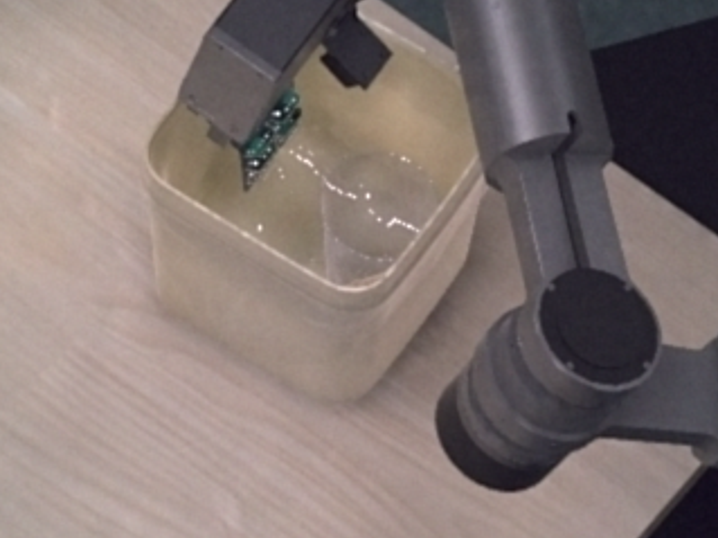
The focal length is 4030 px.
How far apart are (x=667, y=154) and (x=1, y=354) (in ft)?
1.964

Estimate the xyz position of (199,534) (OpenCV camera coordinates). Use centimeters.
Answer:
(-8.8, 14.6, 221.7)

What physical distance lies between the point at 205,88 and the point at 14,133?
34.2 centimetres

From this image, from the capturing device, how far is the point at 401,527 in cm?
222.4

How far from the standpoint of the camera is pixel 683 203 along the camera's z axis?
266.9 cm

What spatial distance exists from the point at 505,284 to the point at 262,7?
0.369 meters

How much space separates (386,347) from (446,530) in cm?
10.6

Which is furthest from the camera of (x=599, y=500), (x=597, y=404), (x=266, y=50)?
(x=599, y=500)

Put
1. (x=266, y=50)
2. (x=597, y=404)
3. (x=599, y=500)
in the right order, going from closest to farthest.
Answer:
(x=597, y=404) < (x=266, y=50) < (x=599, y=500)

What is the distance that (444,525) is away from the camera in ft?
7.304

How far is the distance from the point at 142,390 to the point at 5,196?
0.148 metres

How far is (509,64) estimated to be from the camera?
1.808 meters

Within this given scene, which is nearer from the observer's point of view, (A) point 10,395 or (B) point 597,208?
(B) point 597,208

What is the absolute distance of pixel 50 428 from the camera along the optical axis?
2.244 meters

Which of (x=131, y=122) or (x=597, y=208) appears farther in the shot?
(x=131, y=122)

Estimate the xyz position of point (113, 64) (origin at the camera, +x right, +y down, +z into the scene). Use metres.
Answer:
(-0.144, -0.120, 2.360)

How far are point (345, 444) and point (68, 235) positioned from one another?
0.673ft

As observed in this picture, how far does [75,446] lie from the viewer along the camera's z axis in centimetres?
223.9

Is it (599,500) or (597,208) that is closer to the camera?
(597,208)

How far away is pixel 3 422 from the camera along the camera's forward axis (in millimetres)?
2245

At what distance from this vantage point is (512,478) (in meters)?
1.836

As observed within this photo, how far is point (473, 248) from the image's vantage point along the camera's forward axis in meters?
2.311

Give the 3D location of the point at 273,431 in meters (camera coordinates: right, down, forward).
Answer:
(-0.048, 0.091, 2.250)
